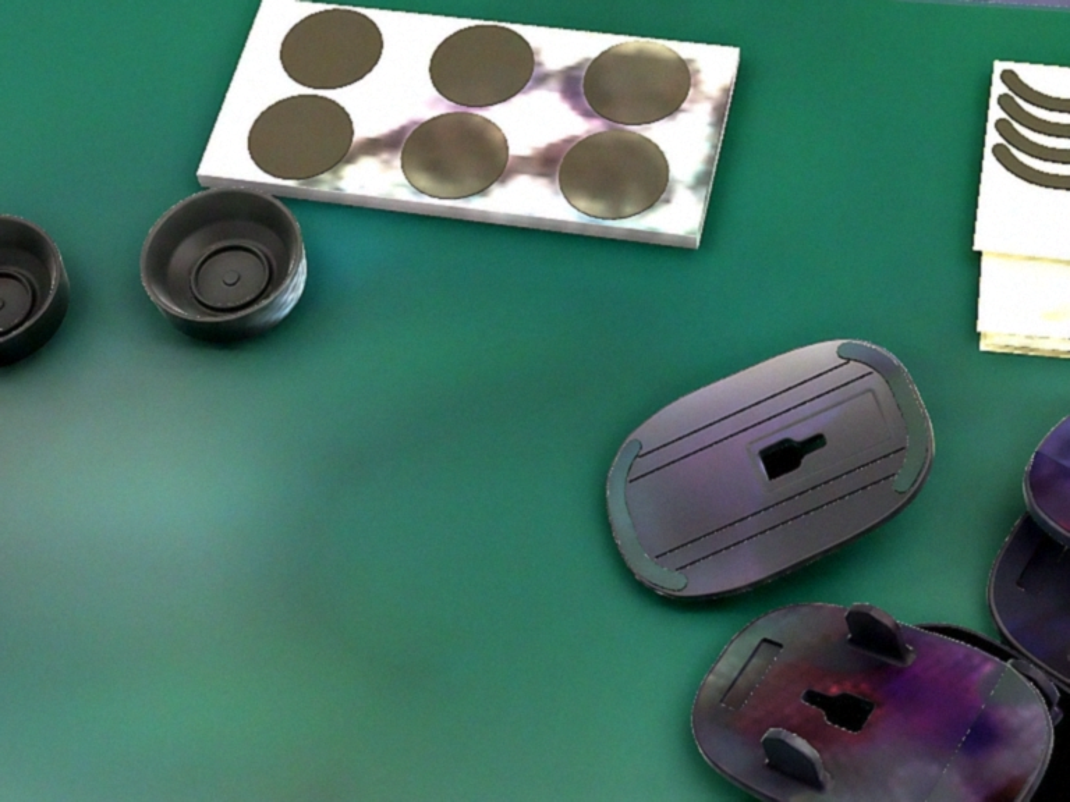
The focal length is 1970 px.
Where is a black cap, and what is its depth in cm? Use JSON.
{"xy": [195, 276], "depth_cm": 84.9}
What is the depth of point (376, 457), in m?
0.802
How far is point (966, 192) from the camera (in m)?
0.840
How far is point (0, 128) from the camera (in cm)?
91.1
